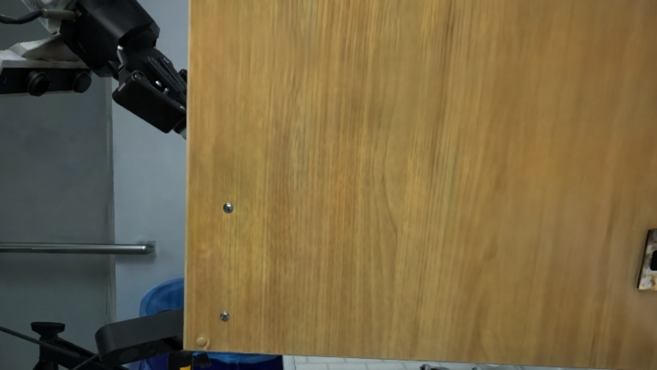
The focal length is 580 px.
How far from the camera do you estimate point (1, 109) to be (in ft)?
6.850

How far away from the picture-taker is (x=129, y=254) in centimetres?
215.0

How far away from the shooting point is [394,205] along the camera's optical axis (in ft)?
1.659

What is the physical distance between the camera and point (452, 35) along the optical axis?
0.475m

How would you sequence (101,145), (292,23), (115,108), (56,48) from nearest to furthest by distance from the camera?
(292,23), (56,48), (115,108), (101,145)

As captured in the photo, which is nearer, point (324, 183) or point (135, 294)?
point (324, 183)

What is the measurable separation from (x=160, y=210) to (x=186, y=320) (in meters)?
1.677

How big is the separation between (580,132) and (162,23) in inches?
69.04

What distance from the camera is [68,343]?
2.428ft

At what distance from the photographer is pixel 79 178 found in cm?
217.7

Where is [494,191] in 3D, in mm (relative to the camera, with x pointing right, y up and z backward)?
(146, -6, -506)

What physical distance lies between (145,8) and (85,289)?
110.9 cm

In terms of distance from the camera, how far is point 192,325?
1.720ft

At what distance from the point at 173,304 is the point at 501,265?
1693mm

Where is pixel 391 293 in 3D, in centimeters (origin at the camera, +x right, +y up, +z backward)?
(5.7, -9.8, -52.4)

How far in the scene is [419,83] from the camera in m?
0.483

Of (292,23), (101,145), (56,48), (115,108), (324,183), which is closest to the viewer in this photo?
(292,23)

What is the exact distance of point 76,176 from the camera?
2173 millimetres

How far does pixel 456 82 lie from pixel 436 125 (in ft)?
0.127

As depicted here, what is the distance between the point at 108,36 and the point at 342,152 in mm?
225

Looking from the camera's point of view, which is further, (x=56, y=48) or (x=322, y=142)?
(x=56, y=48)

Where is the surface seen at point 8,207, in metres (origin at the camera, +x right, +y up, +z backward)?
(-1.202, -0.085, -2.169)

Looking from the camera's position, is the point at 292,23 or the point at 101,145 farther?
the point at 101,145
